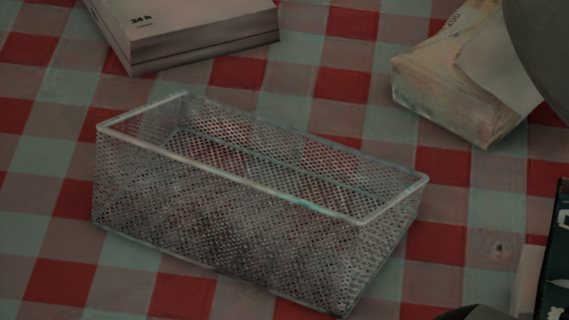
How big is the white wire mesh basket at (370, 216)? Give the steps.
Real span ≈ 20.8 cm
Edges: (96, 145), (392, 250)
Span in the image = √((392 - 96)² + (250 - 145)²) = 314 px
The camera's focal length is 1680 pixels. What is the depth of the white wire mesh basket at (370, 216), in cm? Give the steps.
Depth = focal length × real span / span in the image = 1680 × 20.8 / 314 = 111.3 cm
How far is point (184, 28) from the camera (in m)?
1.27
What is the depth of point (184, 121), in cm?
122.5
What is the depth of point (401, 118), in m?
1.26
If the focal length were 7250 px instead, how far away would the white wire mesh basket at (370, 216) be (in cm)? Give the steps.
Depth = focal length × real span / span in the image = 7250 × 20.8 / 314 = 480.3 cm
